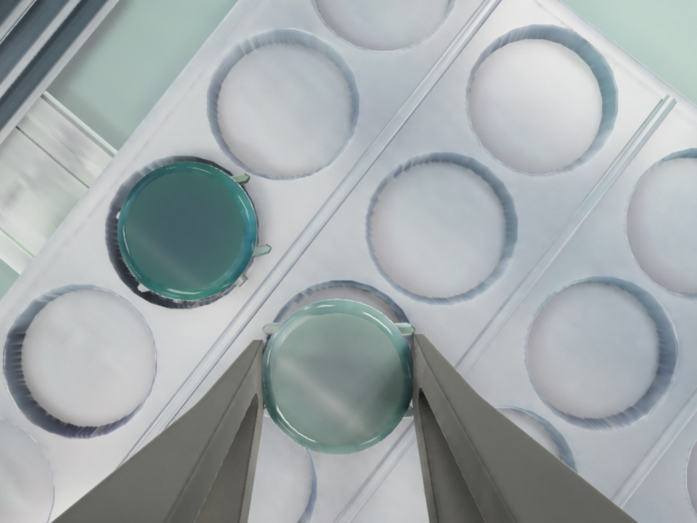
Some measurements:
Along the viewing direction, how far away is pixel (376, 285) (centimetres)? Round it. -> 14 centimeters
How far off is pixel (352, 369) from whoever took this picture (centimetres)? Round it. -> 11 centimeters
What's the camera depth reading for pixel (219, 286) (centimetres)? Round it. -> 13 centimeters
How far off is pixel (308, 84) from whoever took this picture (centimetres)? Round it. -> 14 centimeters
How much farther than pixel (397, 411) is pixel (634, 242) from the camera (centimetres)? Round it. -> 3 centimeters
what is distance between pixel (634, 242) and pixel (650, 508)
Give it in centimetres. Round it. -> 9 centimeters
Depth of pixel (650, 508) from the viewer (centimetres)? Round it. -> 14 centimeters
